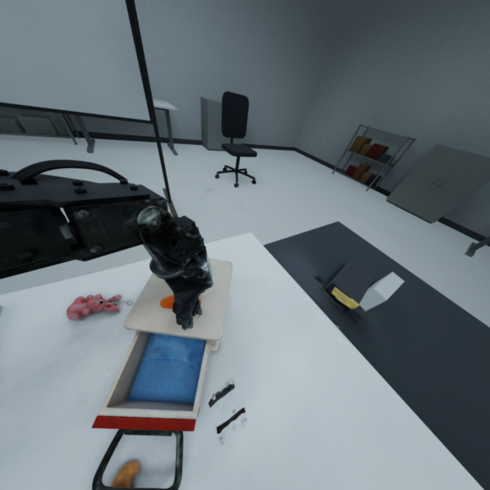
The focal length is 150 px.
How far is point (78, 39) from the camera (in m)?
0.84
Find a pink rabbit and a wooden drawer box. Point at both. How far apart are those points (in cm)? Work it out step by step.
Pink rabbit: at (94, 306), depth ~ 30.6 cm
Wooden drawer box: at (165, 413), depth ~ 18.2 cm
Difference in the image plane ~ 22.7 cm
Depth difference = 30.6 - 18.2 = 12.4 cm
Distance = sqrt(difference in the image plane**2 + depth difference**2) = sqrt(22.7**2 + 12.4**2) = 25.9 cm
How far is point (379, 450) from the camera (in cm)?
25.5
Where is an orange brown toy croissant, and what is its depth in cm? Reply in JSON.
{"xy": [122, 482], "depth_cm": 18.7}
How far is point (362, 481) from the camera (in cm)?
23.0
